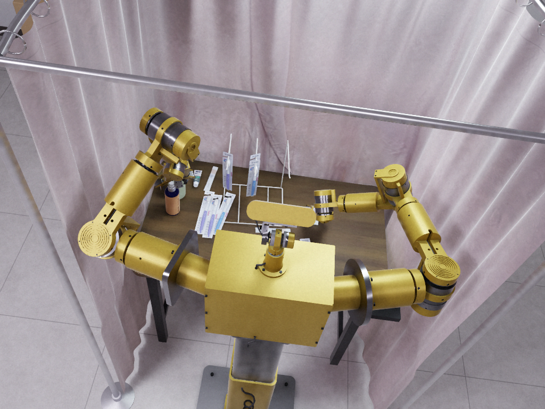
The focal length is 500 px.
Q1. Give the range difference of the blue orange pump bottle at [172, 198] relative to the spot at pixel [148, 190].
A1. 68 cm

Q2. I need to know: is the toothbrush packet at [253, 180] over 90 cm from the camera? Write 1 for yes and 0 for no.
A2. 1

Q3. The spot at pixel [232, 316] nearer to the lens than the spot at pixel [522, 271]? Write 1 for yes and 0 for no.
A3. 1

Q4. depth of the spot at pixel [488, 398]
A4. 249 cm

Q5. Of the two, the spot at pixel [431, 236] and the spot at pixel [517, 304], which one is farther back?
A5. the spot at pixel [517, 304]

Q6. Give me the range from the camera to the spot at pixel [384, 277].
A6. 131 cm

